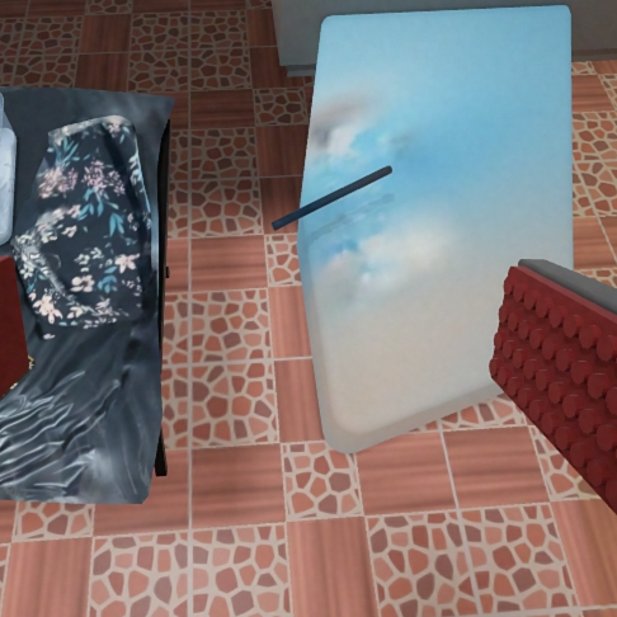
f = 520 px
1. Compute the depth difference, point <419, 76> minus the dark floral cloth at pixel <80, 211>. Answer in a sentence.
The additional distance from the camera to point <419, 76>, beyond the dark floral cloth at pixel <80, 211>, is 50.1 centimetres.
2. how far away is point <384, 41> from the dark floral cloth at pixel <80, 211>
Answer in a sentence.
A string stretched from the dark floral cloth at pixel <80, 211> to point <384, 41> would measure 82.2 centimetres.
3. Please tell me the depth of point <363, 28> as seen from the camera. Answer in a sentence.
Point <363, 28> is at a depth of 114.0 centimetres.
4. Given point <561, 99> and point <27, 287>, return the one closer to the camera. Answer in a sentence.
From the camera's viewpoint, the closer of point <561, 99> and point <27, 287> is point <27, 287>.
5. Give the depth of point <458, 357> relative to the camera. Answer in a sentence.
The picture puts point <458, 357> at a depth of 79.6 centimetres.
